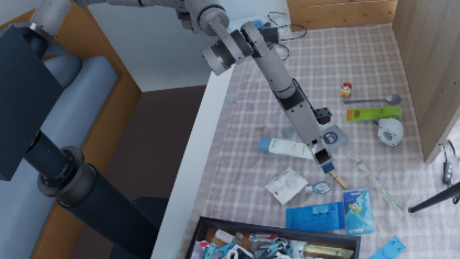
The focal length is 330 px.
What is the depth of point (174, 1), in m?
0.71
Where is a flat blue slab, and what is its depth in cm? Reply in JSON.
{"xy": [395, 250], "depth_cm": 57.6}
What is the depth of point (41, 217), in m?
1.62
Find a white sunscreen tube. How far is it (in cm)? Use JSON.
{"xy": [304, 151], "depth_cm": 80.4}
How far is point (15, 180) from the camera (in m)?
1.61
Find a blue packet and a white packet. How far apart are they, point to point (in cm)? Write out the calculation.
Blue packet: pixel (356, 200), depth ≈ 67.4 cm
White packet: pixel (285, 191), depth ≈ 73.9 cm
Gap in the image plane ≈ 14.8 cm
Depth gap = 73.9 - 67.4 = 6.5 cm
Total distance = √(gap in the image plane² + depth gap²) = √(14.8² + 6.5²) = 16.2 cm
